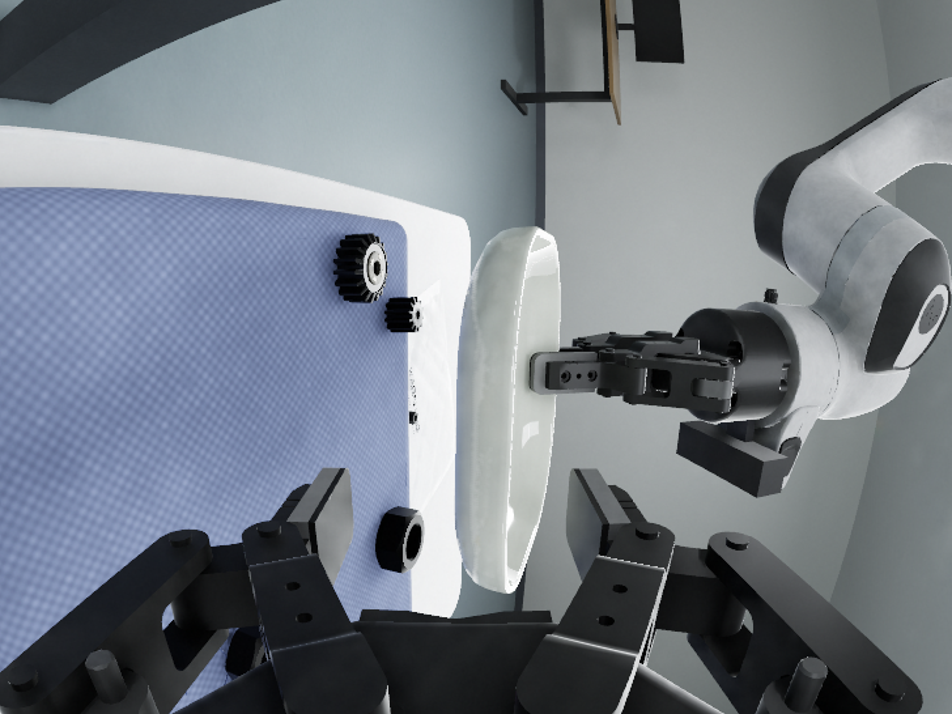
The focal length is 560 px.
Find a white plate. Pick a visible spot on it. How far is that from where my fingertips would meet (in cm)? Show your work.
Where the fingertips would meet: pixel (459, 503), depth: about 15.3 cm
White plate: pixel (511, 287), depth: about 16.5 cm
Forward = object depth - fingertip depth = 16.5 - 15.3 = 1.2 cm
Right of the fingertips: about 1.7 cm
Down from the fingertips: about -6.4 cm
Distance = sqrt(forward^2 + right^2 + down^2) = sqrt(1.2^2 + 1.7^2 + (-6.4)^2) = 6.7 cm
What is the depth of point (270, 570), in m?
0.09
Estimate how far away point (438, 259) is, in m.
0.64
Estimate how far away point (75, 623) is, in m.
0.07
